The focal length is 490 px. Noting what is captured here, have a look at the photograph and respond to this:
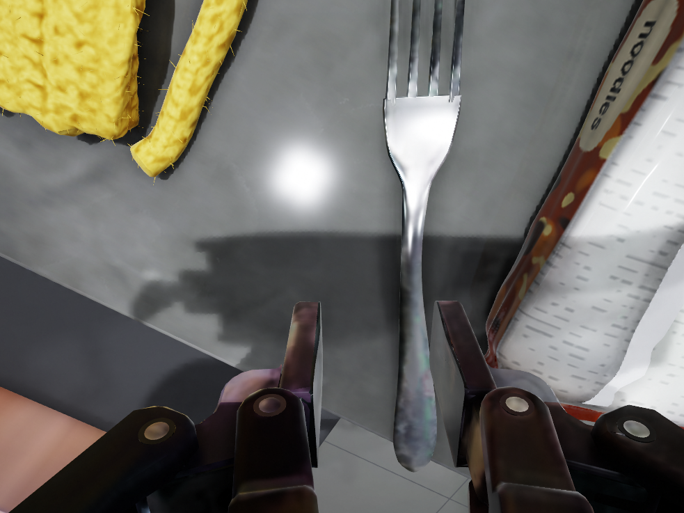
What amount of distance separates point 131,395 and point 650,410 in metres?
0.370

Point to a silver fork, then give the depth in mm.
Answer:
[426, 130], 162 mm

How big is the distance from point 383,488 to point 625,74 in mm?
1526

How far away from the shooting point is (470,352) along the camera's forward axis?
0.105m

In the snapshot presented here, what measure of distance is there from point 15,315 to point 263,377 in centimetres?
33.0

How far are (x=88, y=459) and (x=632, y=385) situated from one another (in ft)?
0.529

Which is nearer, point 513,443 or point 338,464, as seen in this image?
point 513,443

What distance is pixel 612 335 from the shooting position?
0.153 metres

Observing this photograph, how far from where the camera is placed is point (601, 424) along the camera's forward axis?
8.3cm

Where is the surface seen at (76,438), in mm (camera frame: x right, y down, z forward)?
(-202, 139, 374)

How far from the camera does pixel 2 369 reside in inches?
14.58

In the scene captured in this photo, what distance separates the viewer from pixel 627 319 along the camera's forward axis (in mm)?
149

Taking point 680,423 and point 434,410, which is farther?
point 434,410

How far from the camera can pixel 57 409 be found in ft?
1.258

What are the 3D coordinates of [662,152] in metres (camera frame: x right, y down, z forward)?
(0.083, -0.027, 0.125)

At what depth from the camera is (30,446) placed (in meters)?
0.352

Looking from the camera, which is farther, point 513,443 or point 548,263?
point 548,263

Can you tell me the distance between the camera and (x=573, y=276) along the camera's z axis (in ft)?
0.478
